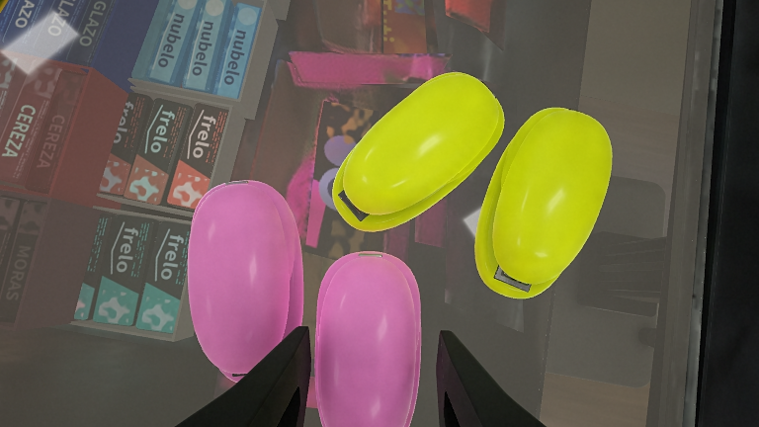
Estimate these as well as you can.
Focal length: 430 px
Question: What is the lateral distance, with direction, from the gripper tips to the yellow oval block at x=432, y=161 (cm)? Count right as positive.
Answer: 1.5

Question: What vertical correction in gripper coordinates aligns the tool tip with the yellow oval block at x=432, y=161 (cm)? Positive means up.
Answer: 4.2

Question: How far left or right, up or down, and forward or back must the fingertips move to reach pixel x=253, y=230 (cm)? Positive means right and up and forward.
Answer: -3.3, 2.6, 1.4

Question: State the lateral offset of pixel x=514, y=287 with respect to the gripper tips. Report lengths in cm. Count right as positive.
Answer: 4.1

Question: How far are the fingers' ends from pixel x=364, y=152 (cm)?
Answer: 5.2

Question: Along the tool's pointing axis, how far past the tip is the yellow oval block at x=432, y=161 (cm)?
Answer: 2.5

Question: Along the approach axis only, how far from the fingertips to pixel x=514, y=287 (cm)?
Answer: 1.9

